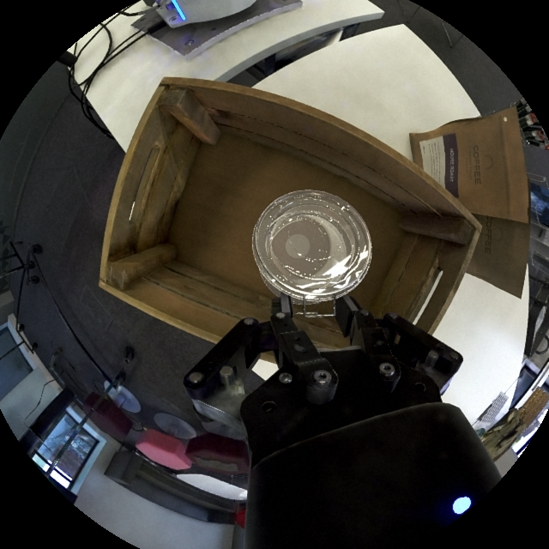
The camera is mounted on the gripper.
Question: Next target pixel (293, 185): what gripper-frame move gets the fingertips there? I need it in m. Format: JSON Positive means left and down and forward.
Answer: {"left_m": 0.004, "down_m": -0.101, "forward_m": 0.139}

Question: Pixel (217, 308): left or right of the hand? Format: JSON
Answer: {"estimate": "left"}

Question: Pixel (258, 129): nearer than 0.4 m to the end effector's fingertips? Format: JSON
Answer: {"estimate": true}

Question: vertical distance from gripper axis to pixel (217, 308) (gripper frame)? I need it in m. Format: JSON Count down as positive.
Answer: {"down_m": 0.035}

